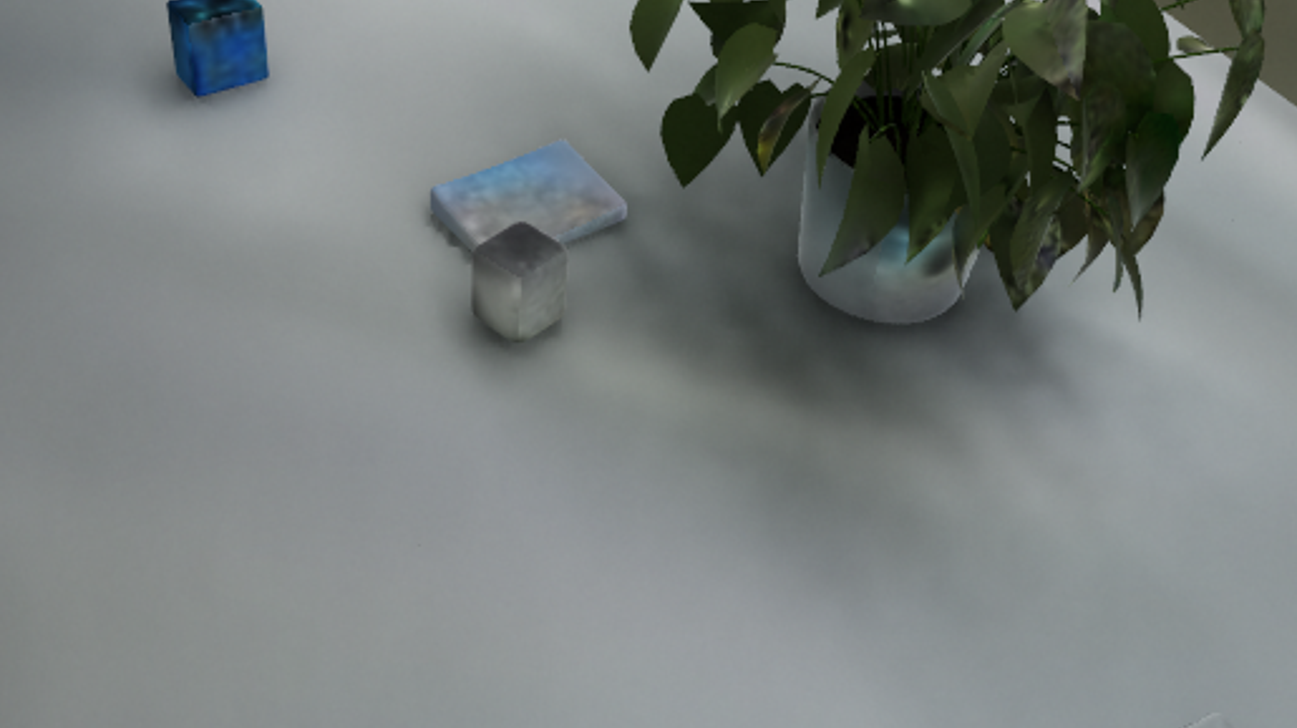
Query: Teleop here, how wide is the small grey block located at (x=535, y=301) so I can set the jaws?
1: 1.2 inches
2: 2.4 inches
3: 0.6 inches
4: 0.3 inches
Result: 2
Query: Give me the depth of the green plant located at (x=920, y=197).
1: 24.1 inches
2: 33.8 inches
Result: 2
